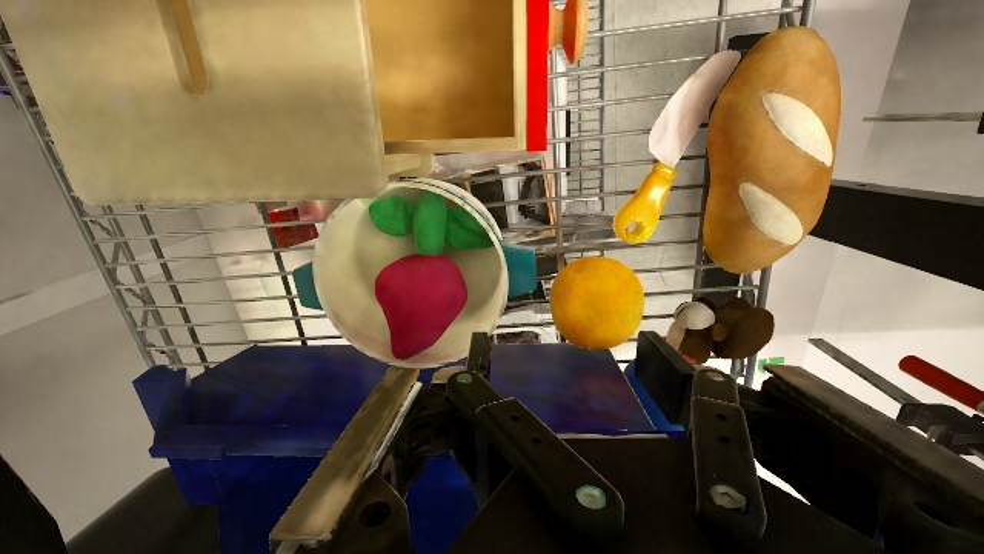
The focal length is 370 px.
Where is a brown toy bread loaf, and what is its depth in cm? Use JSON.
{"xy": [766, 162], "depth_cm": 20.6}
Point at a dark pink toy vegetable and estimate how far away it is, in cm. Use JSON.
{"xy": [417, 310], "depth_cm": 24.5}
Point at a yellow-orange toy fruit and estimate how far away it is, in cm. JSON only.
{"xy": [581, 310], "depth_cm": 23.6}
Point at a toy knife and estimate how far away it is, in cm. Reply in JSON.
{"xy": [668, 130], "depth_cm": 24.6}
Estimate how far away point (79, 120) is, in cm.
16.6
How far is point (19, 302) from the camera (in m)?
0.65
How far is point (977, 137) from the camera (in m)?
0.87
